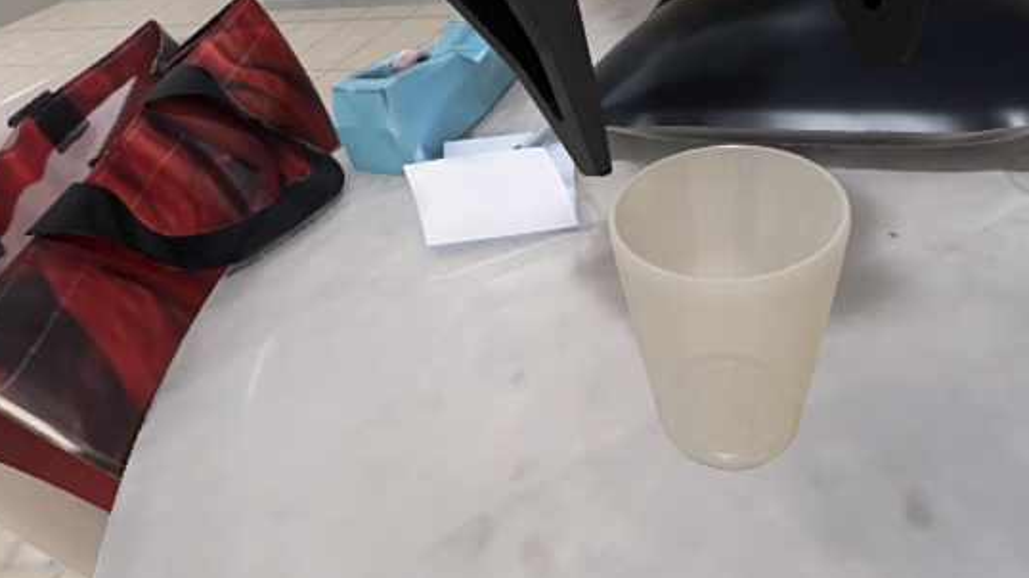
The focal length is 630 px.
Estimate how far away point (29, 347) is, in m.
0.294
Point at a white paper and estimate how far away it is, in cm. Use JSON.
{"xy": [521, 200], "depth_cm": 34.9}
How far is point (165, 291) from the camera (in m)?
0.380
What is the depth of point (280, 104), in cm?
50.8
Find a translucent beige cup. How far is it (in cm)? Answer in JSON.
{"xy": [708, 291], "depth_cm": 16.2}
